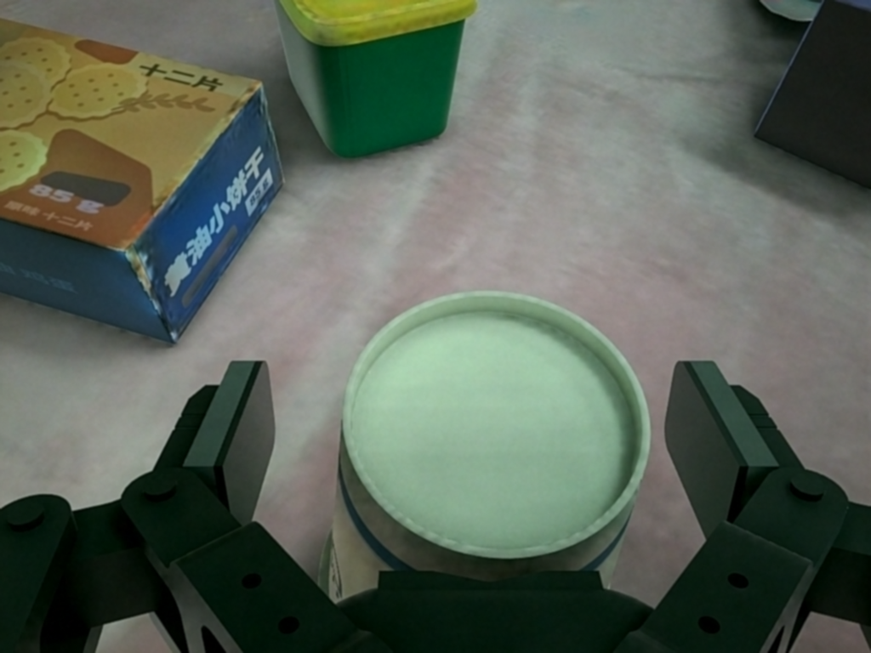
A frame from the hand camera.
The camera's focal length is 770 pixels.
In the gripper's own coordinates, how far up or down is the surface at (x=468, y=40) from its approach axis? The surface at (x=468, y=40) is 34 millimetres up.
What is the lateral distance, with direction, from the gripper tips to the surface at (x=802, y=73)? 144 millimetres to the right or so.
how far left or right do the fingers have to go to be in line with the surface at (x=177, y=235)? Looks like 92 millimetres to the left.
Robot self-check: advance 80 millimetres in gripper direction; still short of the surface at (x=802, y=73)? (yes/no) Yes.
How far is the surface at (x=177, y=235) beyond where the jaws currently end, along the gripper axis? I'd say 92 millimetres.
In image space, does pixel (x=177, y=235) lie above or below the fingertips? Pixel (x=177, y=235) appears above the fingertips in the camera image.
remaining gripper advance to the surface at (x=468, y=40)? Around 269 millimetres forward.
